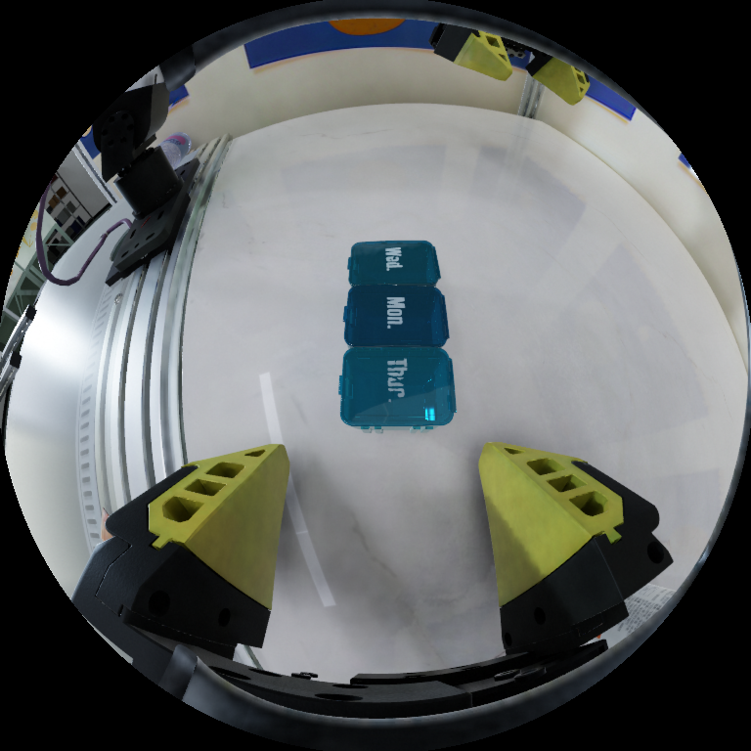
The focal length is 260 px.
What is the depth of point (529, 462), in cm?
7.1
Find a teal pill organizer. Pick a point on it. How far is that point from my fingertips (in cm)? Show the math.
Where the fingertips would meet: pixel (384, 454), depth: about 9.8 cm
Teal pill organizer: pixel (385, 363), depth: about 9.2 cm
Forward = object depth - fingertip depth = 9.2 - 9.8 = -0.6 cm
Right of the fingertips: about 0.0 cm
Down from the fingertips: about -3.5 cm
Straight-line distance = sqrt(forward^2 + right^2 + down^2) = sqrt((-0.6)^2 + 0.0^2 + (-3.5)^2) = 3.6 cm
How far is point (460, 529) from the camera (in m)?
0.094
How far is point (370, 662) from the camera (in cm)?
7.0
